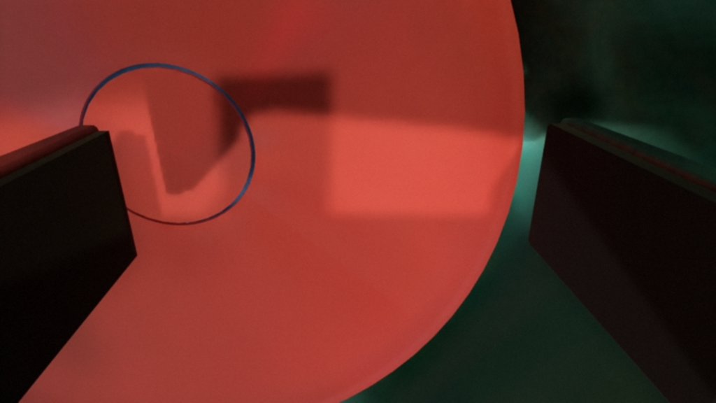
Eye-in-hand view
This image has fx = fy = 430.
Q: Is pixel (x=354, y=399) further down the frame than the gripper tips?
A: Yes.
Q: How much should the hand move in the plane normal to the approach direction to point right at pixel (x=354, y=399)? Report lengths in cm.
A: Move 0.5 centimeters to the right and 9.2 centimeters down.
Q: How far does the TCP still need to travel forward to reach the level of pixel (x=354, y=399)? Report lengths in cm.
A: Roughly 2.9 centimeters.
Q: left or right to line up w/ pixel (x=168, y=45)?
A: Left, that's it.
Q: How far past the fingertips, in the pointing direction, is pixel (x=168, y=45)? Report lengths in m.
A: About 0.021 meters, forward only.
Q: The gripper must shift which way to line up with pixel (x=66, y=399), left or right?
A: Left, judging by the image.
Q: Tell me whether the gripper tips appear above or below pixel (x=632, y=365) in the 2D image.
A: The gripper tips appear above pixel (x=632, y=365) in the 2D image.
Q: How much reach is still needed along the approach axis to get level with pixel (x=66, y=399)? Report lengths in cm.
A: Estimated 1.0 centimeters.
